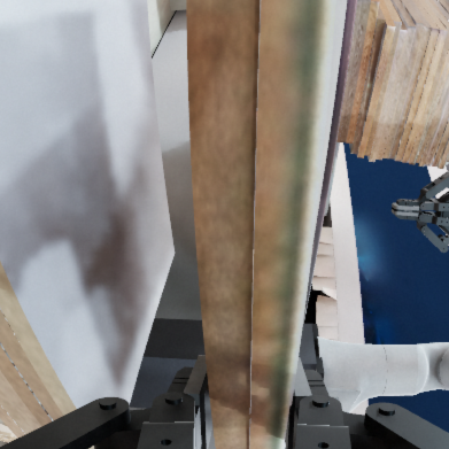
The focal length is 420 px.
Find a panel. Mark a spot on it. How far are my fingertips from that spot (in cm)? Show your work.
Where the fingertips would meet: at (249, 386), depth ~ 15.2 cm
Panel: at (219, 106), depth ~ 7.0 cm
Ahead = object depth - fingertip depth = 7.0 - 15.2 = -8.2 cm
Right of the fingertips ~ -0.3 cm
Down from the fingertips ~ -7.0 cm
Total distance = sqrt(ahead**2 + right**2 + down**2) = sqrt((-8.2)**2 + (-0.3)**2 + (-7.0)**2) = 10.8 cm
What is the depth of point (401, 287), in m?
1.465
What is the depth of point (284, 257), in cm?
8.8
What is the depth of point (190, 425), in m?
0.091
